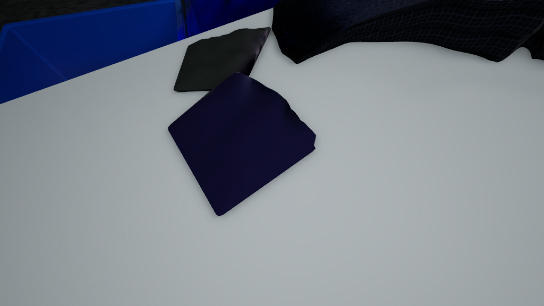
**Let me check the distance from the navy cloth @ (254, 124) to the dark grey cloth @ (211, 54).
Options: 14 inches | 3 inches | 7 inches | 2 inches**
7 inches

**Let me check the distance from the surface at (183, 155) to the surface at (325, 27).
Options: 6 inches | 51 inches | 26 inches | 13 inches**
13 inches

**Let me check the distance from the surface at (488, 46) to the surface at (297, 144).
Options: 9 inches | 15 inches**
15 inches

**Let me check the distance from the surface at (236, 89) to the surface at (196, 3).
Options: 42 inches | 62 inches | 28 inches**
28 inches

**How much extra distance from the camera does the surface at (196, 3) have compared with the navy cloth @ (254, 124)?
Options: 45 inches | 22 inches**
22 inches

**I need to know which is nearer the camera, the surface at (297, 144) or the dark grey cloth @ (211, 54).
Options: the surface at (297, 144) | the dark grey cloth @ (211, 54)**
the surface at (297, 144)

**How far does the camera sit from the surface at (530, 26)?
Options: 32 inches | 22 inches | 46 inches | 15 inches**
15 inches

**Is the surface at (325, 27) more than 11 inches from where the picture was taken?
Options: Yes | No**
Yes

